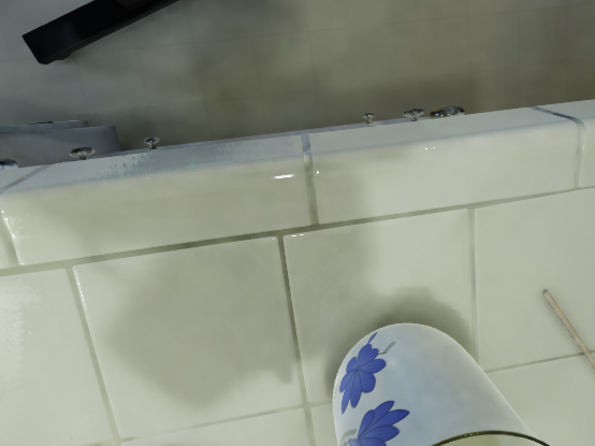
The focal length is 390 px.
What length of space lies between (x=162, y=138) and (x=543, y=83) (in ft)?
3.683

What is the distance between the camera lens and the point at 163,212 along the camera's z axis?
0.209 meters

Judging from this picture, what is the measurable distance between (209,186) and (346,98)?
0.949 meters

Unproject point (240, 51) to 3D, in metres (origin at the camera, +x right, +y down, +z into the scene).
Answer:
(-0.151, -0.465, 1.034)

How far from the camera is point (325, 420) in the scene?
0.810 ft

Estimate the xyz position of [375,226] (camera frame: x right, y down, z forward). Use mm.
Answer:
(45, 1, 217)

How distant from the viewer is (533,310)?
0.766ft

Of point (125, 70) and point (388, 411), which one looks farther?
point (125, 70)

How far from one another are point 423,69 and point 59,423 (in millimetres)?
1109

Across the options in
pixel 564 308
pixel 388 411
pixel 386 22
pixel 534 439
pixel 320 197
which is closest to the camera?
pixel 534 439

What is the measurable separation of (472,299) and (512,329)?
3.6 cm

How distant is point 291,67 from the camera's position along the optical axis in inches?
41.25

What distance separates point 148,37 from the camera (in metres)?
1.020

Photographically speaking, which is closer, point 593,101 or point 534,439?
point 534,439

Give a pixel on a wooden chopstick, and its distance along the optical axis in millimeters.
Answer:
[584, 350], 239 millimeters

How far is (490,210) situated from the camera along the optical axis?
0.217m

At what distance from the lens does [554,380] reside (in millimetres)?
247

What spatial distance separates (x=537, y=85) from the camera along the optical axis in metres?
1.079
